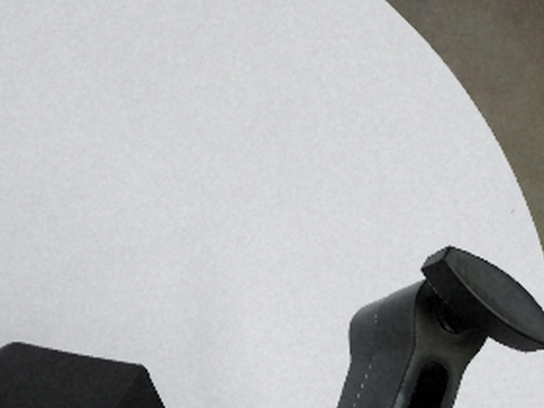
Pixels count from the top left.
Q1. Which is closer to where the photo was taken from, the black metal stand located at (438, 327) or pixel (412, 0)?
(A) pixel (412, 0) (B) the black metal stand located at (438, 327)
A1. (B)

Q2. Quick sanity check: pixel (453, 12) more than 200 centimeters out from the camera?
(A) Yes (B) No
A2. (B)

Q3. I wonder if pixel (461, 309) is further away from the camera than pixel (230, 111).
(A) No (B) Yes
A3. (A)

